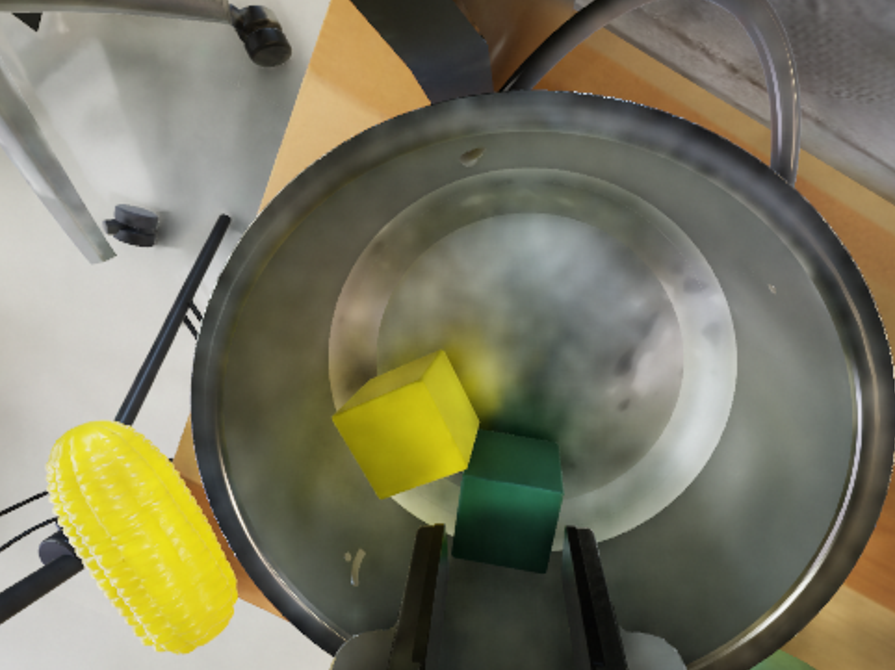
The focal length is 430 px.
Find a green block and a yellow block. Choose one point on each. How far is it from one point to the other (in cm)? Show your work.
Green block: at (504, 515), depth ≈ 12.4 cm
Yellow block: at (392, 422), depth ≈ 11.8 cm
Gap across the image ≈ 4.1 cm
Depth gap = 12.4 - 11.8 = 0.6 cm
Total distance = √(gap across the image² + depth gap²) = √(4.1² + 0.6²) = 4.1 cm
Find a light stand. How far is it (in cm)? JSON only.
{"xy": [56, 557], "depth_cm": 40.3}
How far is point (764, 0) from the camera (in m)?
0.066
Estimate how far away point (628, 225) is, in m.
0.127
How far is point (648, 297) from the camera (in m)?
0.134
